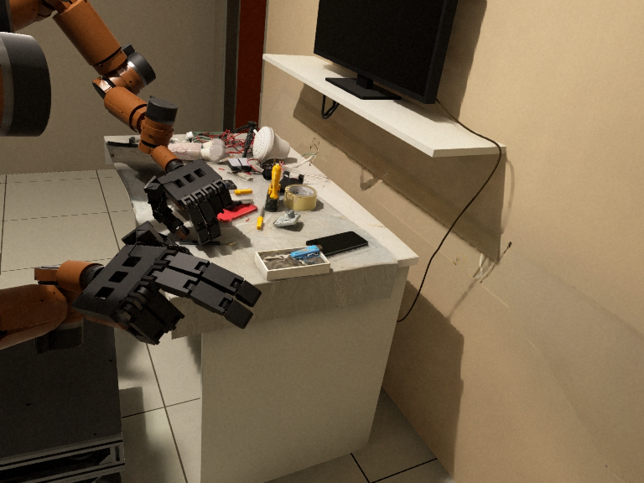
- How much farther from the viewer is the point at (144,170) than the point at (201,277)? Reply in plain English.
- How much farther the point at (144,170) is than the point at (201,277) from the camera: 1.01 m.
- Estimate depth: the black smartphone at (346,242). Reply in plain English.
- Along the camera's viewing axis, the black smartphone at (346,242) is 1.41 m out.
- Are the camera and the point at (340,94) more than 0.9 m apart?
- Yes
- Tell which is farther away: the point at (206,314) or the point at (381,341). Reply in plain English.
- Looking at the point at (206,314) and the point at (381,341), the one further back is the point at (381,341).
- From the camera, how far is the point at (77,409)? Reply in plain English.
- The point at (77,409) is at a depth of 1.29 m.
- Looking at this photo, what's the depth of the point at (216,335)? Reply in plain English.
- The distance between the camera and the point at (216,335) comes out to 1.25 m.
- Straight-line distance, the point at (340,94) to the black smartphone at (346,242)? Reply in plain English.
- In the real scene, the point at (340,94) and the black smartphone at (346,242) are separated by 0.53 m, point to point.
